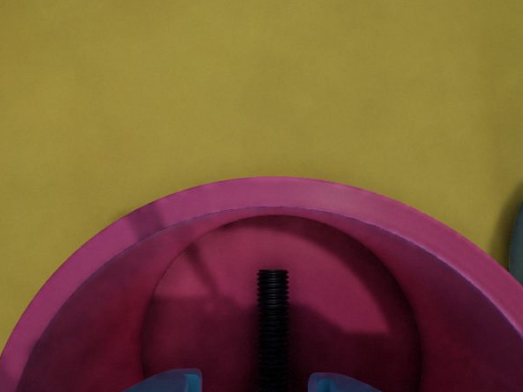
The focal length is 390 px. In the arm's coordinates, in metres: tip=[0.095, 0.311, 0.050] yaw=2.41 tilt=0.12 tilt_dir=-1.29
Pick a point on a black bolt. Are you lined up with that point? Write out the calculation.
Black bolt: pixel (273, 325)
Spot straight below the gripper: (238, 340)
Offset right in the image ~ 0.009 m
Offset up in the image ~ 0.007 m
Image right, in the arm's axes = (cos(yaw), sin(yaw)) = (cos(2.41), sin(2.41)) = (-0.744, 0.668)
Image up, in the arm's axes = (-sin(yaw), cos(yaw)) = (-0.668, -0.744)
Move = offset right * image right + offset up * image up = 0.009 * (-0.744, 0.668) + 0.007 * (-0.668, -0.744) = (-0.011, 0.001) m
Target = tip + move = (0.095, 0.311) + (-0.011, 0.001) = (0.084, 0.312) m
Distance to move = sqrt((-0.011)**2 + 0.001**2) = 0.011 m
Lined up (within 0.02 m)? 0.011 < 0.02, so yes
